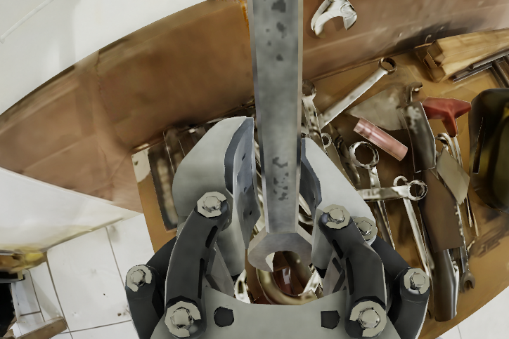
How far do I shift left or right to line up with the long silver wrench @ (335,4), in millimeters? right 50 millimeters
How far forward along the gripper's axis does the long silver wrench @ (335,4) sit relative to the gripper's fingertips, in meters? roughly 0.174 meters
